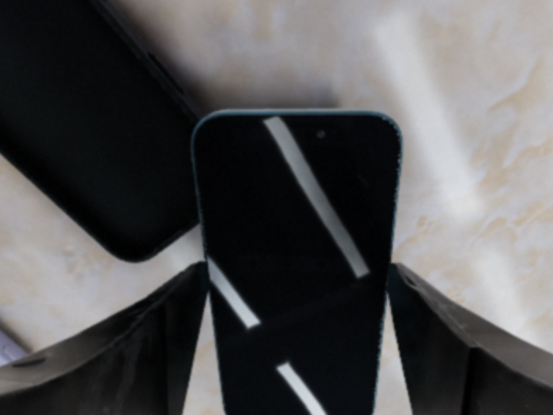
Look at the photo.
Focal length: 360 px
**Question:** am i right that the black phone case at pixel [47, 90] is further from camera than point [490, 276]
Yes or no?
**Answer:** No.

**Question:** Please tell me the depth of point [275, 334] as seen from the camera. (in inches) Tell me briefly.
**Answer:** 5.9 inches, roughly.

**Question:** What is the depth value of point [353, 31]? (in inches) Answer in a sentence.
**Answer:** It's about 5.7 inches away.

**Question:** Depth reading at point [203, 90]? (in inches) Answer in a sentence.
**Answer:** That's 6.2 inches.

